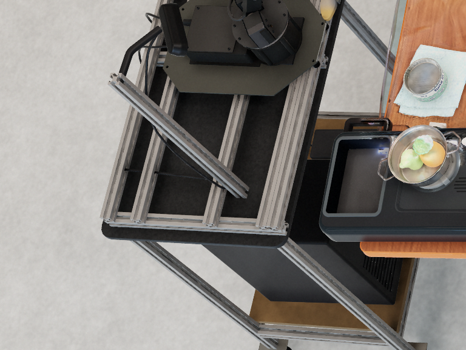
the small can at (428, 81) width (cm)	7
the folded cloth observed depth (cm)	368
